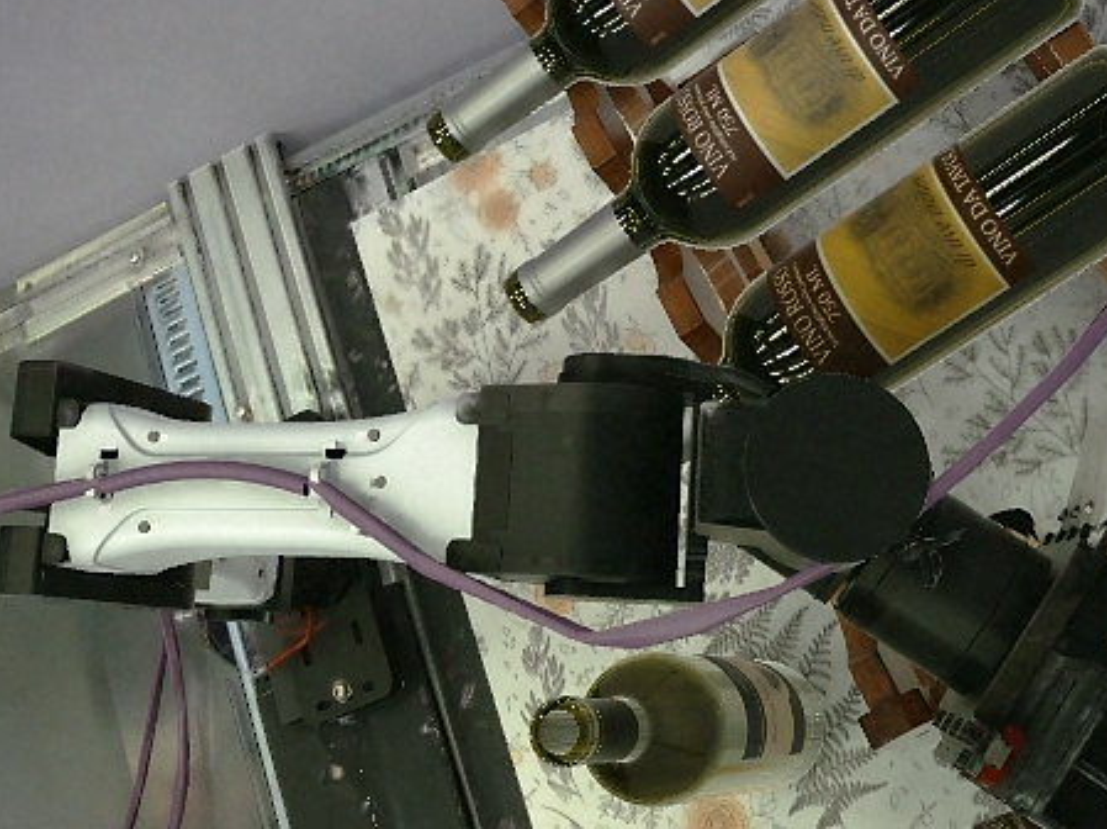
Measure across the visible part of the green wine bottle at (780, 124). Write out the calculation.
Actual size ~ 7.3 cm
Endpoints: (732, 52), (824, 189)
Size in the image = sqrt((824 - 732)**2 + (189 - 52)**2) = 165 px
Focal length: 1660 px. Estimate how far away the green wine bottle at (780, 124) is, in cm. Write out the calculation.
Distance from the camera = focal length * actual size / size in the image = 1660 * 7.3 / 165 = 73.4 cm
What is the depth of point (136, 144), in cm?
115.6
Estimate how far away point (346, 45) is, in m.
1.126
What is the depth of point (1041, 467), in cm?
95.0
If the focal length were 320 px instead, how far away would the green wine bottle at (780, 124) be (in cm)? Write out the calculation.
Distance from the camera = focal length * actual size / size in the image = 320 * 7.3 / 165 = 14.2 cm
